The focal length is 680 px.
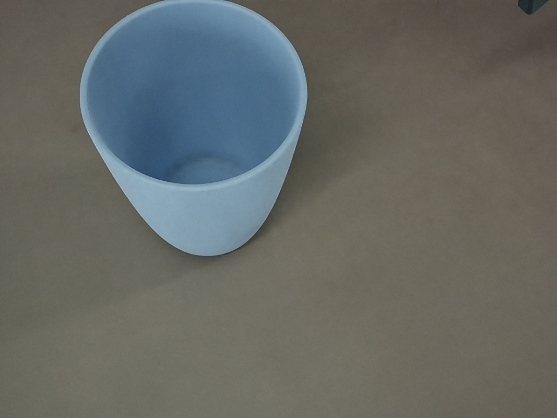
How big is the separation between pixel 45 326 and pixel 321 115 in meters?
0.172

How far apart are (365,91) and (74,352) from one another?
0.199 meters

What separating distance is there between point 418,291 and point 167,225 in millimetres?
131

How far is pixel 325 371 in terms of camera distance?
1.028 feet

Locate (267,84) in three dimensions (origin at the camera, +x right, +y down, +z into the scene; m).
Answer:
(-0.004, -0.051, 0.279)

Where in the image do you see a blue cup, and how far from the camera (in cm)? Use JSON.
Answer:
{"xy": [178, 154], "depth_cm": 33.6}

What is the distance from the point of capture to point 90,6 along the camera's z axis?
14.99 inches

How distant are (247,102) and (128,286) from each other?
4.05 inches

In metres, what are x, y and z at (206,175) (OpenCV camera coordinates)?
(-0.036, -0.016, 0.341)

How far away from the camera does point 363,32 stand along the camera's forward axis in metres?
0.385

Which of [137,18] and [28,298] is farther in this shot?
[28,298]

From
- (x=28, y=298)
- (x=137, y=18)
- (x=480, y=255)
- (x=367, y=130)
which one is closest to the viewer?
(x=137, y=18)

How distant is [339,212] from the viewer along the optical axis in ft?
1.126

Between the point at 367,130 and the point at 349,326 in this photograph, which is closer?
the point at 349,326

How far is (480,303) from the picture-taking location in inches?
12.98

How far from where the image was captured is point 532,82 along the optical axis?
0.379 m

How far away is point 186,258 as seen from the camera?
330 millimetres

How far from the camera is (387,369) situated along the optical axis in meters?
0.315
